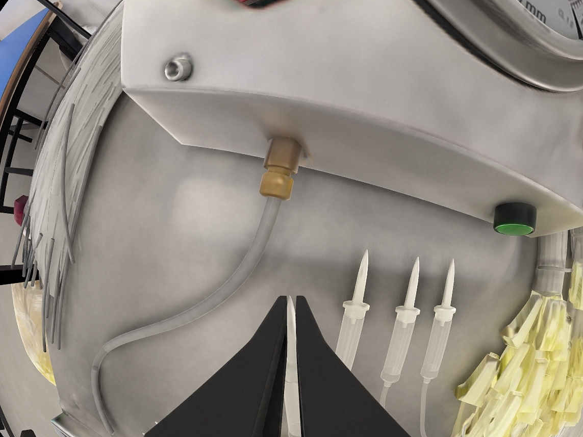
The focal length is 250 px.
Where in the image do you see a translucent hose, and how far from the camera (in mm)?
[186,317], 117 mm

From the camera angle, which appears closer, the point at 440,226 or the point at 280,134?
the point at 280,134

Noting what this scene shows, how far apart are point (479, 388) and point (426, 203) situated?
5.35 inches

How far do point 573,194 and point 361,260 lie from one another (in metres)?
0.13

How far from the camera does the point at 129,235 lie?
0.15 meters

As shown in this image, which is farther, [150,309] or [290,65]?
[150,309]

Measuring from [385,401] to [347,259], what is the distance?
10.5cm

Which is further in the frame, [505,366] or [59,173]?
[59,173]

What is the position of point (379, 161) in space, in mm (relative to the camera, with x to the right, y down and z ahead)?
(37, -25, 102)

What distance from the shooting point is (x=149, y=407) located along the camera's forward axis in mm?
138

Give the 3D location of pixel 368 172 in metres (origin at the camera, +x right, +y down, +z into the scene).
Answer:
(0.037, -0.022, 0.118)

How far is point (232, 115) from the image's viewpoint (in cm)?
8.9

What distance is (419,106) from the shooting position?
0.217ft

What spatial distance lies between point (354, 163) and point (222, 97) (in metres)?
0.07

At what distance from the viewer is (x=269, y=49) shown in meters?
0.06

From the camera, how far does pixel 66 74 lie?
0.18 m

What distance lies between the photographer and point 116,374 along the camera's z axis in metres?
0.14

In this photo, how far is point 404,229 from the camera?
5.52 inches
